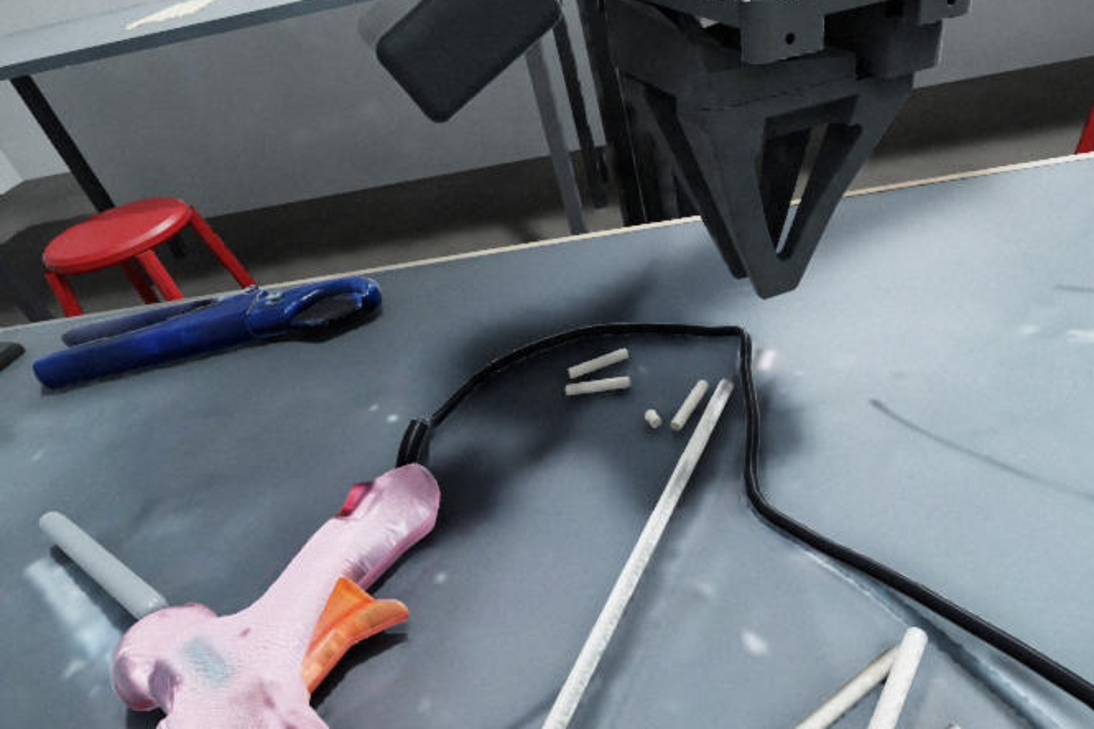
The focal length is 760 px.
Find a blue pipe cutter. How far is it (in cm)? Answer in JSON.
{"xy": [234, 313], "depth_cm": 41.4}
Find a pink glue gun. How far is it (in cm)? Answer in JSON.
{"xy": [245, 691], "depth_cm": 21.1}
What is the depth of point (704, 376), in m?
0.324
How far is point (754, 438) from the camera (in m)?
0.281
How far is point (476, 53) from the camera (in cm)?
17.7
